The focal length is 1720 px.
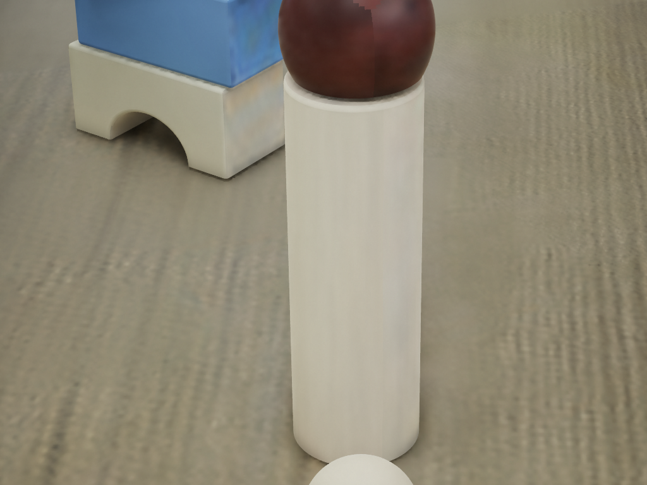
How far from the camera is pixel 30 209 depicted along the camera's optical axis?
19.61 inches

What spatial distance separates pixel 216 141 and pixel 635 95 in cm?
14.4

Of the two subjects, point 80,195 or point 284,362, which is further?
point 80,195

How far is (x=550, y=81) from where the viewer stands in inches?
22.45

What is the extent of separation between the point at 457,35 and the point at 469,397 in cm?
22.3

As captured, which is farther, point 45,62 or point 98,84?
point 45,62

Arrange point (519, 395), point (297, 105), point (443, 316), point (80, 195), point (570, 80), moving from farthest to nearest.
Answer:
point (570, 80) → point (80, 195) → point (443, 316) → point (519, 395) → point (297, 105)

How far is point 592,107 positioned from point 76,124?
16.5cm

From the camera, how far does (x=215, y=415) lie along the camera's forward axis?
1.339 ft

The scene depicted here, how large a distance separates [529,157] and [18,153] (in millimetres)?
157

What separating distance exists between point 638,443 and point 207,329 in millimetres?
114

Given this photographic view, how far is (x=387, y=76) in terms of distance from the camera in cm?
34.2

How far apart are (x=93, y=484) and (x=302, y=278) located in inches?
2.67

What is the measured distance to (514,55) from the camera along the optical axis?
1.933ft

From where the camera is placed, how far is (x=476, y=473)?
0.39m

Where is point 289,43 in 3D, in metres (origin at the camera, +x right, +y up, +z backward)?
(-0.007, 0.040, -0.345)

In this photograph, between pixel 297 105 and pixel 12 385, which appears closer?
pixel 297 105

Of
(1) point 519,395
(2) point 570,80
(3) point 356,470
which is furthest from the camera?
(2) point 570,80

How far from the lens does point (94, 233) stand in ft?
1.59

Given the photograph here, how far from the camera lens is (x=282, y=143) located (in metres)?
0.53

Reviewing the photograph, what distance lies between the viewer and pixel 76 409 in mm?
411

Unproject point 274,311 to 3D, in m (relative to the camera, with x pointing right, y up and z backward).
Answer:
(-0.013, -0.018, -0.448)

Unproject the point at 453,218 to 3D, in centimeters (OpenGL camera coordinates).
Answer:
(3.7, 0.7, -49.0)
